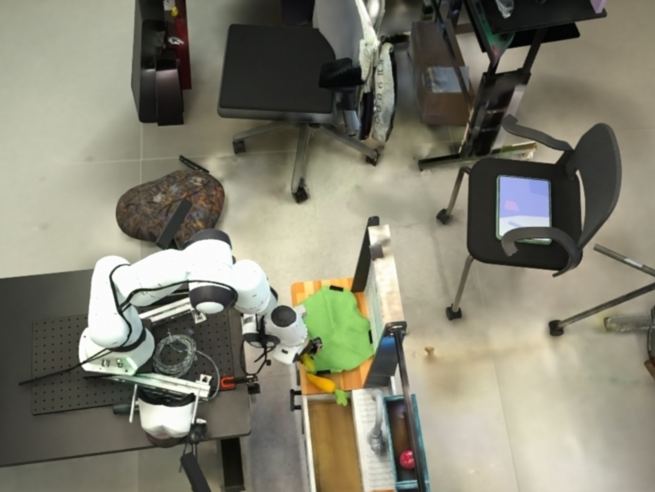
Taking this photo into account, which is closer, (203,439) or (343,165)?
(203,439)

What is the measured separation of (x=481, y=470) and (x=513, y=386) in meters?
0.364

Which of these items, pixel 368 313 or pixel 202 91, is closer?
pixel 368 313

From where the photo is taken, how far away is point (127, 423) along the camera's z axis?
256.9 cm

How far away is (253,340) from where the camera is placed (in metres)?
2.477

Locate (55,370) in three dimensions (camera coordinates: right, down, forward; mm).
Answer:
(-829, 378, 2628)

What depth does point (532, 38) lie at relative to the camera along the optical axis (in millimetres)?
3227

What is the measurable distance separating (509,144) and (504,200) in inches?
31.37

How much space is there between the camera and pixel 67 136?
389.9 centimetres

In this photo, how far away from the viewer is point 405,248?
12.086 feet

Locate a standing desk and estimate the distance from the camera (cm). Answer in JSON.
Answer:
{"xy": [535, 24], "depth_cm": 302.4}

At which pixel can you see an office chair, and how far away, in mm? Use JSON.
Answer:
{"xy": [271, 88], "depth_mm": 3361}

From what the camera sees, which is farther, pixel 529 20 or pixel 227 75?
pixel 227 75

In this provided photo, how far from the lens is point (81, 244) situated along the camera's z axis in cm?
364.5

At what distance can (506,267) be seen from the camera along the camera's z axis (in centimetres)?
365.6

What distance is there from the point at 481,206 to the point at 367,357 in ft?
2.584

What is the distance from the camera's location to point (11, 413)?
8.447 ft

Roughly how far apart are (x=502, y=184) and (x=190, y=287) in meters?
1.537

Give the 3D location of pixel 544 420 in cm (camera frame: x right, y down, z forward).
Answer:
(83.2, 67.2, 335.0)
